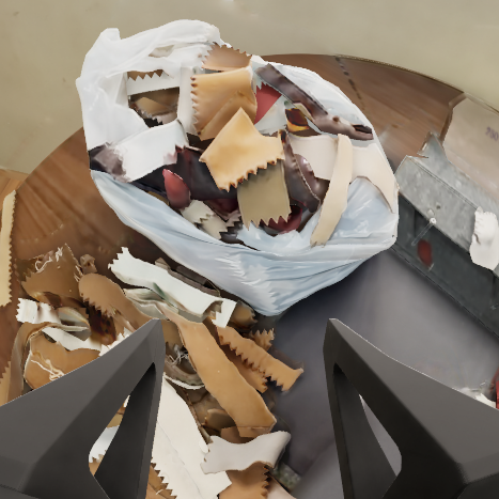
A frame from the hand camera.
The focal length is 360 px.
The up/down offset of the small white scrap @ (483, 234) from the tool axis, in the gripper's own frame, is 0.067 m down.
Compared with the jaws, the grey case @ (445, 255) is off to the right.
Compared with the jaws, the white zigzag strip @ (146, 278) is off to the left.
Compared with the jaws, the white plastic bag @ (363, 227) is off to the right.
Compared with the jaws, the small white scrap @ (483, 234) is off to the right.
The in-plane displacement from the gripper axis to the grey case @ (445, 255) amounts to 0.244 m right and 0.118 m down.
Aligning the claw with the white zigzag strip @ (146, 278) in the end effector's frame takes 0.100 m left and 0.122 m down.
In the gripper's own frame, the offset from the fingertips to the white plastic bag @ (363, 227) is 0.105 m right, 0.049 m down and 0.188 m forward.
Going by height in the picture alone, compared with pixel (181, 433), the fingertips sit higher.
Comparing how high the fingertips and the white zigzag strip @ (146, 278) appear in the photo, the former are lower.
